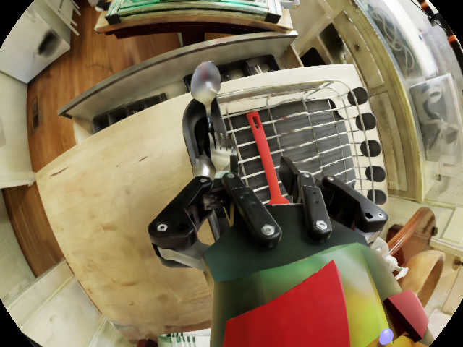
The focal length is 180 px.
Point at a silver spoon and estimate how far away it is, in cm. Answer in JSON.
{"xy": [206, 82], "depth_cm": 21.1}
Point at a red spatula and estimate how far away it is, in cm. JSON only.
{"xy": [280, 199], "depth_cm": 35.0}
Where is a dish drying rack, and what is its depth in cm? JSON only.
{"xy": [356, 100], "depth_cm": 30.1}
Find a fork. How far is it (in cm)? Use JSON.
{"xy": [216, 157], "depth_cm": 22.8}
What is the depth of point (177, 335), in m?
0.292
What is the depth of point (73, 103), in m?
0.348
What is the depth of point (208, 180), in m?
0.117
